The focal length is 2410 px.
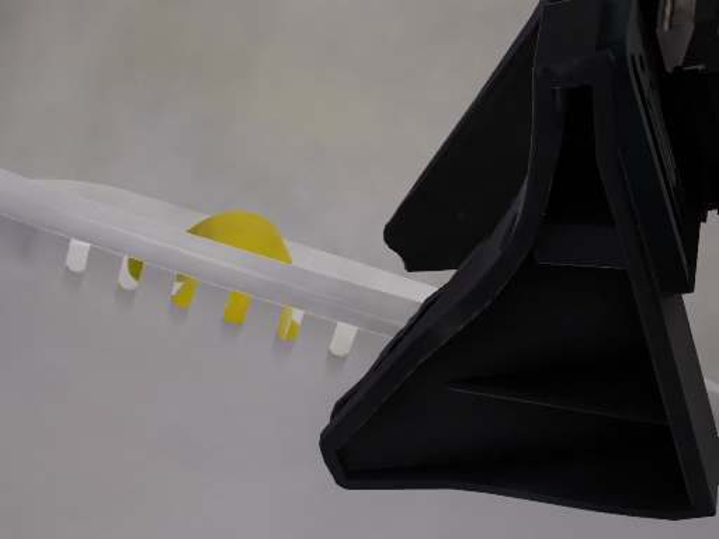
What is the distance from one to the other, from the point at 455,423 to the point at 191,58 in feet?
1.08

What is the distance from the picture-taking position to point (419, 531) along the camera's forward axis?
550 mm

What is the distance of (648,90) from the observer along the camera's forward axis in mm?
399

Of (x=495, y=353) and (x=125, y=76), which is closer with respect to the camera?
(x=495, y=353)

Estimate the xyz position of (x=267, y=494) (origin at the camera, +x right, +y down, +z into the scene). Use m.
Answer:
(-0.021, 0.052, 0.551)

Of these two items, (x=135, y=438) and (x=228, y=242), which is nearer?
(x=135, y=438)

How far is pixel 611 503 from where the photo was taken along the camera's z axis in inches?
17.56

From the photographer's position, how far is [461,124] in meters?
0.51

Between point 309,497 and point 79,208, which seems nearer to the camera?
point 79,208

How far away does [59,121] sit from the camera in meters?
0.77

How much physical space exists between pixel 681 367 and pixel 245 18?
1.195 feet

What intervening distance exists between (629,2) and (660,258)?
0.144 ft

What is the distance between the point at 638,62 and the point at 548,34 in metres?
0.01

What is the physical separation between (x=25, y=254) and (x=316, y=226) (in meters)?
0.27

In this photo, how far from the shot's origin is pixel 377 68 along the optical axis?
0.77m

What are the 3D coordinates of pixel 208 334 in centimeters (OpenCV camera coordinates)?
(-3.3, 1.4, 52.6)

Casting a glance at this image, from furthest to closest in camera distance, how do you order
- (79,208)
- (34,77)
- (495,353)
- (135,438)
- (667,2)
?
(34,77) > (135,438) > (79,208) > (495,353) > (667,2)

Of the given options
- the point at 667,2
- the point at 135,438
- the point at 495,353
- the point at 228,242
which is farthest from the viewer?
the point at 228,242

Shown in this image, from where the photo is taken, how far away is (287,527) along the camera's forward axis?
55.6cm

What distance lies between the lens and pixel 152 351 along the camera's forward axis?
53.2 cm

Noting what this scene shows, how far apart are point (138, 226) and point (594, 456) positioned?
11.2 centimetres

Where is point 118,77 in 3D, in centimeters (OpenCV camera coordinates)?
(-7.7, -6.1, 77.1)

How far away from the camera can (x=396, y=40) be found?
0.76 m
